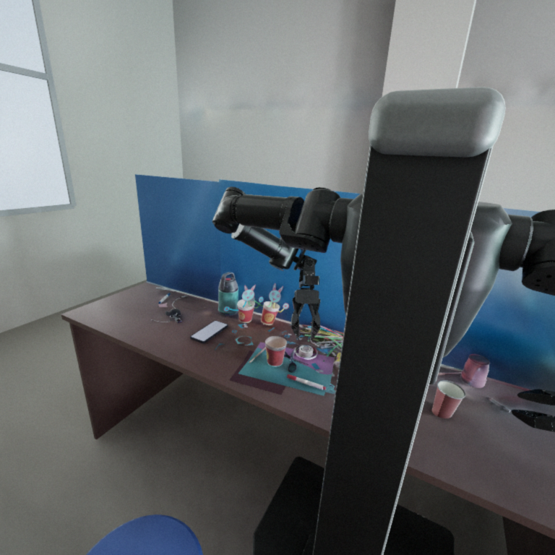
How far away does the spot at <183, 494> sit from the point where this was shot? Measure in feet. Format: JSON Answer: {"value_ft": 4.6}
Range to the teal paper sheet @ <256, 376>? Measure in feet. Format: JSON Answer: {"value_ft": 3.4}
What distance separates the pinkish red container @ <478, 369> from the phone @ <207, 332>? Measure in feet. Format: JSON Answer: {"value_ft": 3.2}
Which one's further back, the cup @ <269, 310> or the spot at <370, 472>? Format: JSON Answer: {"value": "cup @ <269, 310>"}
